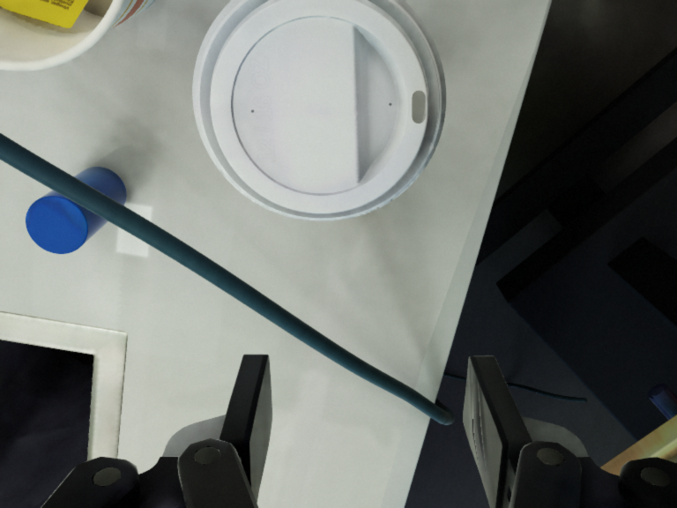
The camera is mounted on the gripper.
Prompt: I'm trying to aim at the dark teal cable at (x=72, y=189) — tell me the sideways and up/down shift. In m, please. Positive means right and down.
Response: -0.110, -0.030

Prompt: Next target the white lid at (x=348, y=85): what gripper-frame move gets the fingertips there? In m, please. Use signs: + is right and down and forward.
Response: -0.005, -0.070, 0.071

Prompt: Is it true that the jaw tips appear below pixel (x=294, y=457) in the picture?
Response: no

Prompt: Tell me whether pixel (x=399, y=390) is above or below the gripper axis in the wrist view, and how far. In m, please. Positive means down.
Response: 0.110

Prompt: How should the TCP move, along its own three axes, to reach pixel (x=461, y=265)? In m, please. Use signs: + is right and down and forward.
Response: 0.066, 0.050, 0.196

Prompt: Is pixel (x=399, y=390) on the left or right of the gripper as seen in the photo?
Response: right

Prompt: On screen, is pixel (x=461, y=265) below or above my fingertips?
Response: above

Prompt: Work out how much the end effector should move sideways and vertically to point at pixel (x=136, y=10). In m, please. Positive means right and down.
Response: -0.097, -0.093

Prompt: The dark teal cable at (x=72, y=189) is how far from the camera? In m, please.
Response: 0.242

